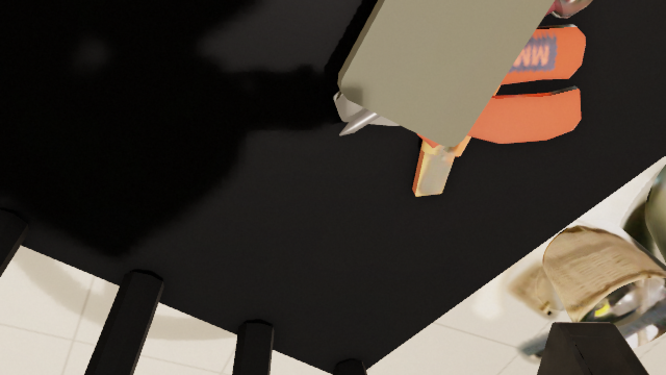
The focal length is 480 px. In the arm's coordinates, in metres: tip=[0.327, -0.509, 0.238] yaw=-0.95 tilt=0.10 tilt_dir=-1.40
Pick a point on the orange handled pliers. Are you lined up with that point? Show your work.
Orange handled pliers: at (534, 124)
Spot straight below the gripper: (272, 2)
Error right in the image: about 0.166 m
Error up in the image: about -0.074 m
Image right, in the arm's axes = (cos(yaw), sin(yaw)) = (cos(-0.95), sin(-0.95)) = (0.582, -0.813)
Image up, in the arm's axes = (-sin(yaw), cos(yaw)) = (0.813, 0.582)
Move = error right * image right + error up * image up = 0.166 * (0.582, -0.813) + (-0.074) * (0.813, 0.582) = (0.036, -0.178) m
New position = tip + move = (0.327, -0.509) + (0.036, -0.178) = (0.363, -0.687) m
Distance to move = sqrt(0.036^2 + (-0.178)^2) = 0.182 m
Lined up (within 0.02 m)? 0.182 >= 0.02, so no
